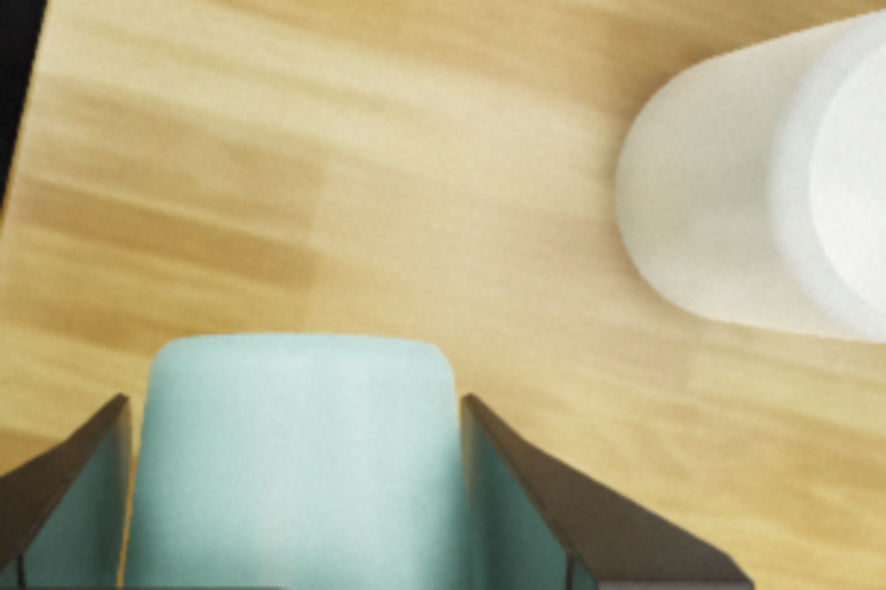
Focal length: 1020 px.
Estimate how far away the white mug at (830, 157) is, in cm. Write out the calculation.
Physical size ≈ 6.4 cm
Edges: (830, 24), (830, 336)
Size in the image = 336 − 24 = 312 px
Distance from the camera = focal length × physical size ÷ size in the image = 1020 × 6.4 ÷ 312 = 20.9 cm
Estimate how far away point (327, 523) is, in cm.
16.2
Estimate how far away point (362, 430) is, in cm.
16.6
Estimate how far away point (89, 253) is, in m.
0.268
